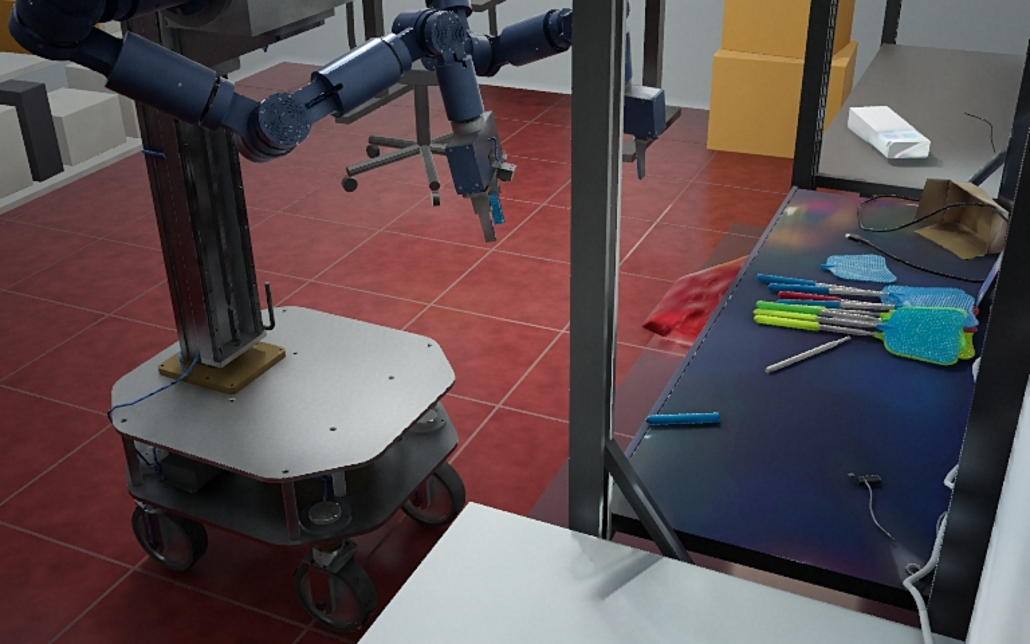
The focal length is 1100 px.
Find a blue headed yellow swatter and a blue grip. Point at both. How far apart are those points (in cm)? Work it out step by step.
Blue headed yellow swatter: at (888, 330), depth ~ 159.4 cm
Blue grip: at (665, 420), depth ~ 141.9 cm
Offset across the image ~ 36.5 cm
Depth offset = 159.4 - 141.9 = 17.5 cm
Straight-line distance = sqrt(offset across the image**2 + depth offset**2) = sqrt(36.5**2 + 17.5**2) = 40.5 cm
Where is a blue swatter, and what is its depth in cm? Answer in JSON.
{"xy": [935, 302], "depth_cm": 166.2}
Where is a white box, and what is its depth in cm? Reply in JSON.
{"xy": [871, 128], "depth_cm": 232.2}
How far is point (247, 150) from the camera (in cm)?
157.7
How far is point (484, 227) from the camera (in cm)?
168.8
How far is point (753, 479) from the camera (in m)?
1.32
